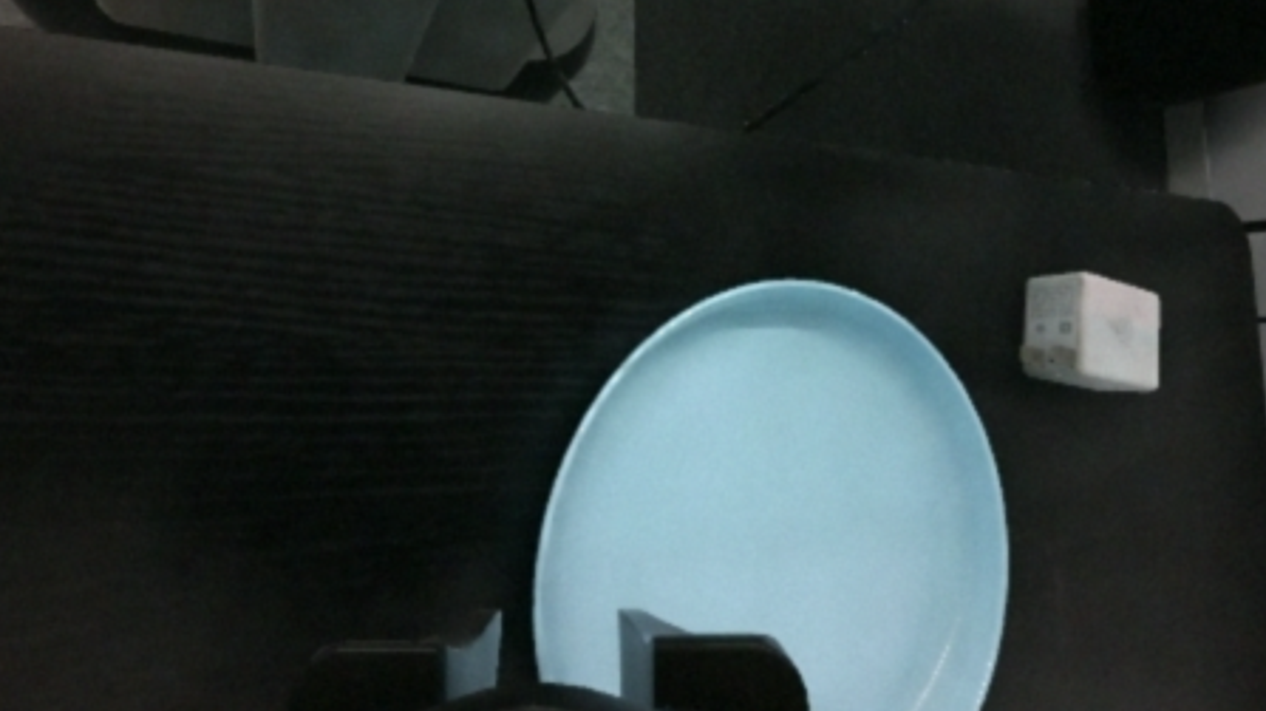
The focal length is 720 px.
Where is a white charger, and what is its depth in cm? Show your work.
Position in the image: (1105, 327)
Opposite edges: (1025, 331), (1157, 331)
Size in the image = 1157 - 1025 = 132 px
True size ≈ 5.5 cm
Depth = focal length * true size / size in the image = 720 * 5.5 / 132 = 30.0 cm
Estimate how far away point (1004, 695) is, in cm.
28.8
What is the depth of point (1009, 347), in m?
0.308
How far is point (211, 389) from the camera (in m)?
0.182
